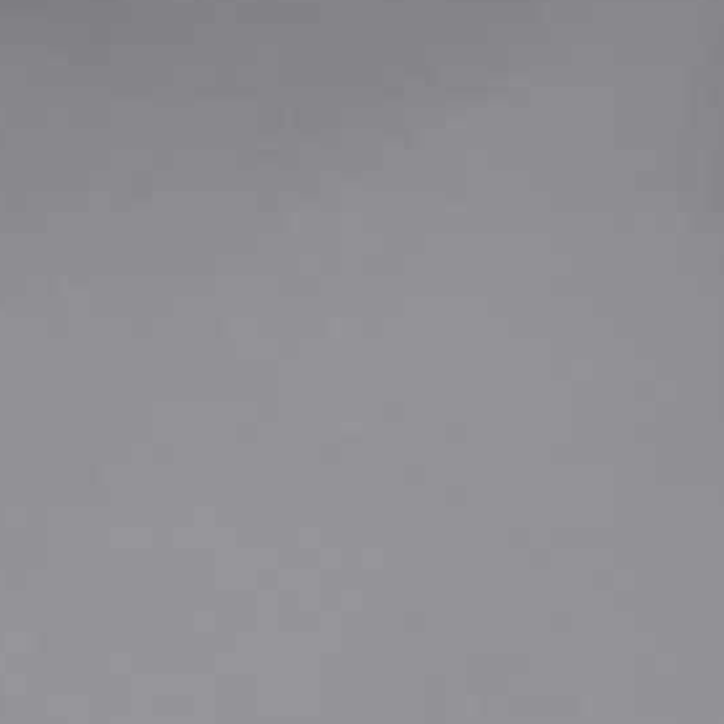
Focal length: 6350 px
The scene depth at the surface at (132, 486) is 67.8 cm.
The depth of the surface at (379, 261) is 69.1 cm.
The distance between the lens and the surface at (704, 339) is 69.0 cm.
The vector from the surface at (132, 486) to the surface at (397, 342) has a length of 3.4 cm.
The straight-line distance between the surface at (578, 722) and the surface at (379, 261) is 5.7 cm.
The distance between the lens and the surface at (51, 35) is 70.0 cm.
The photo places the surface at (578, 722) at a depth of 67.0 cm.
